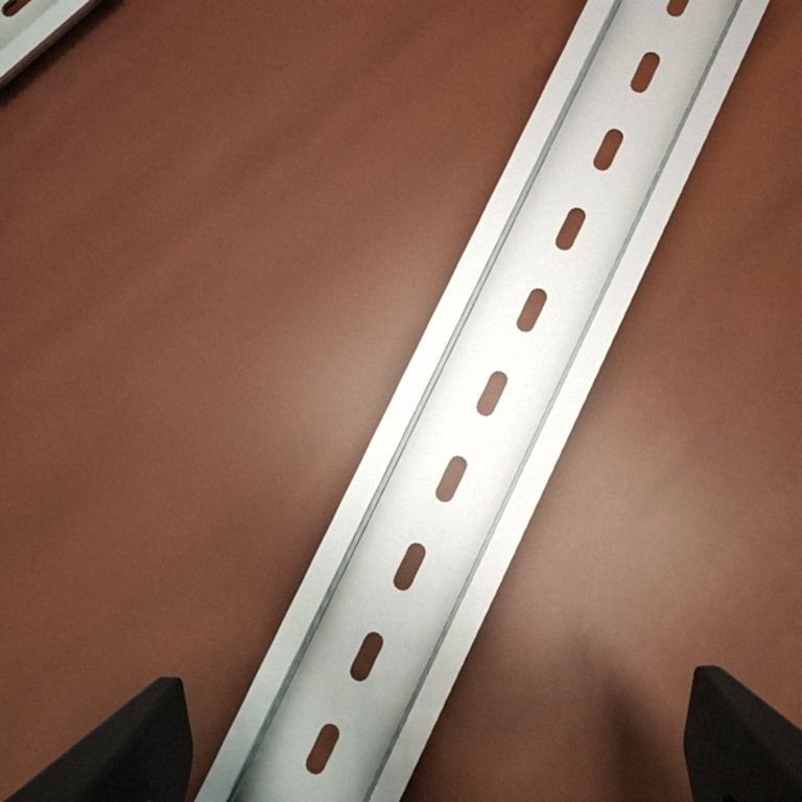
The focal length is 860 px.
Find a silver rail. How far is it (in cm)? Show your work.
Location: (523, 262)
Edge pixels: (409, 365), (564, 441)
Span in pixels = √((564 − 409)² + (441 − 365)²) = 173 px
True span ≈ 3.5 cm
Distance = focal length × true span / span in pixels = 860 × 3.5 / 173 = 17.4 cm
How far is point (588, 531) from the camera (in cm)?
17.5
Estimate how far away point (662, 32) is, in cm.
19.0
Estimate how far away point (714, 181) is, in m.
0.185
